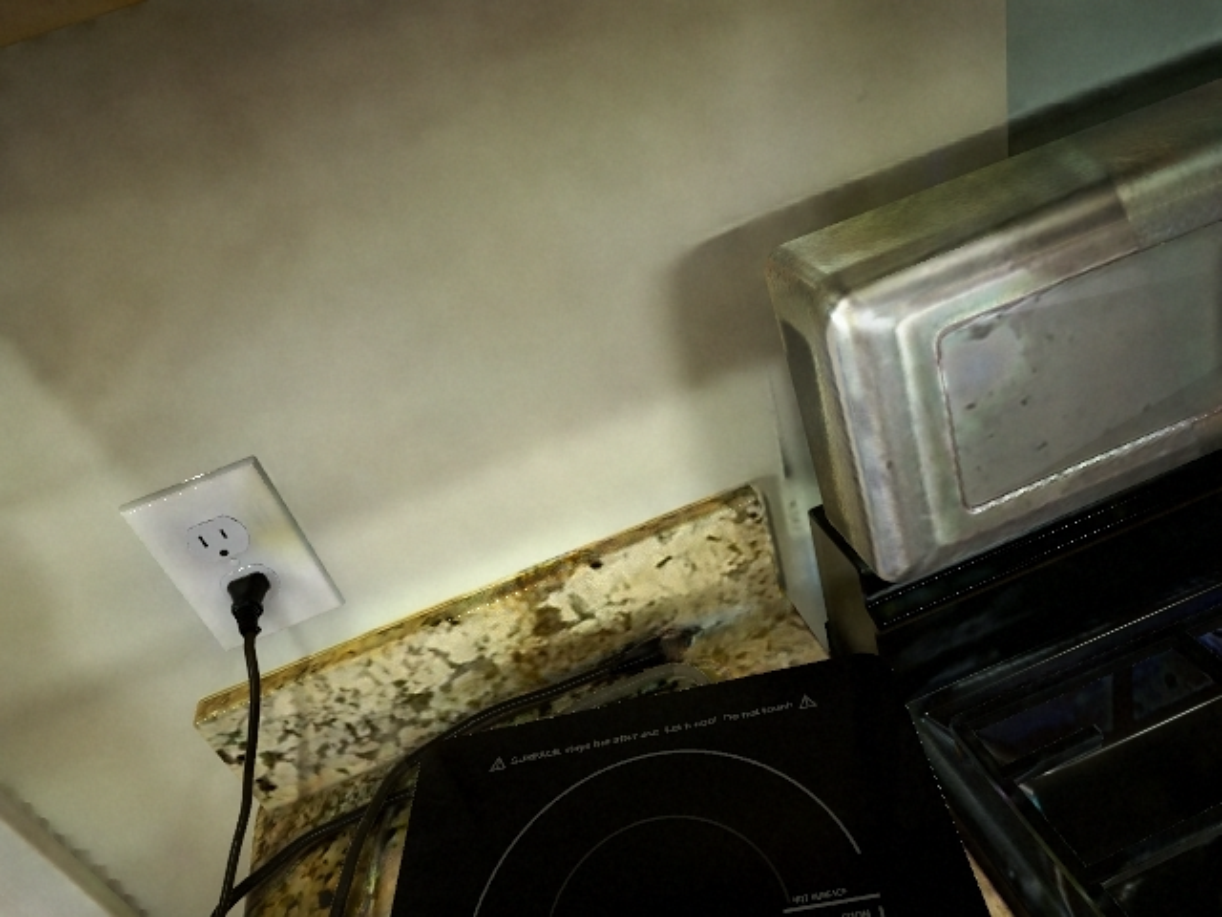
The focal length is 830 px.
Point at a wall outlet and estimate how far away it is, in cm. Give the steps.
Location: (212, 541)
Opposite edges: (179, 588), (293, 516)
Span in pixels = √((293 − 179)² + (588 − 516)²) = 135 px
Physical span ≈ 8.2 cm
Depth = focal length × physical span ÷ span in pixels = 830 × 8.2 ÷ 135 = 50.4 cm
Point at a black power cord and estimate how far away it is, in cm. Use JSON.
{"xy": [254, 707], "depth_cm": 49.4}
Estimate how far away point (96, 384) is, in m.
0.45
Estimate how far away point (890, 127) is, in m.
0.50
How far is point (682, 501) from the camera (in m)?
0.59
